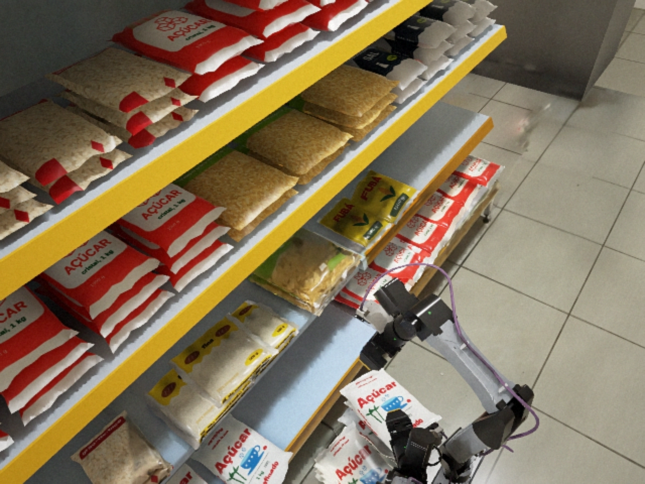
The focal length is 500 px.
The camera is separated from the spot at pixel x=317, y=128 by 119.2 centimetres.
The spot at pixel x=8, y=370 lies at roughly 71.4 centimetres from the camera.
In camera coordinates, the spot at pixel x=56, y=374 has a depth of 76.6 centimetres.
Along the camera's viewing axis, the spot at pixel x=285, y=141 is 116.2 centimetres out.
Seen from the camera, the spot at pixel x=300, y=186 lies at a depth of 115.9 centimetres.
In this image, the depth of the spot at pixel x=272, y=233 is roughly 105.8 centimetres.
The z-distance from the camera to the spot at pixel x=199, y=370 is 115.0 centimetres.
